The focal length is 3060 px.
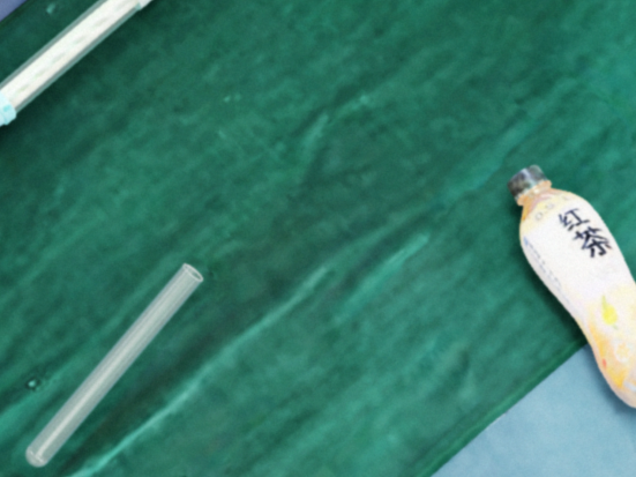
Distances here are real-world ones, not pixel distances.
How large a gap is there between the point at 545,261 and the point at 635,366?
4.26 inches

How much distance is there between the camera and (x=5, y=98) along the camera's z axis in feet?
7.814

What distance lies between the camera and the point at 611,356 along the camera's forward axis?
231.1 cm

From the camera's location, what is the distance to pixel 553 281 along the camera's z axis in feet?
7.669

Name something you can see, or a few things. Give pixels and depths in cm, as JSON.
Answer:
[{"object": "toy water pump", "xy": [14, 98], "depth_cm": 238.6}, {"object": "glass tube", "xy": [150, 318], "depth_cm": 233.7}, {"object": "drink bottle", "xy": [618, 318], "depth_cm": 231.2}]

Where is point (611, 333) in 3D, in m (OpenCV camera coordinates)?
(0.222, 0.072, 2.312)

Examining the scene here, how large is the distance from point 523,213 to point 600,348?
12.4cm

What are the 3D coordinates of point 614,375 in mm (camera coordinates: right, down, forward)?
(224, 104, 2313)

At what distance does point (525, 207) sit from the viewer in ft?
7.742

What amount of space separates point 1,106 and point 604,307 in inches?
19.40

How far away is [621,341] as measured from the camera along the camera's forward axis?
2306 millimetres

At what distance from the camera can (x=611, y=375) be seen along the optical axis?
91.20 inches

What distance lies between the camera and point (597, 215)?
2.350 m

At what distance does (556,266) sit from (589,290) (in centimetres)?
3.1

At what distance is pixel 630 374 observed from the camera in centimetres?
230.2
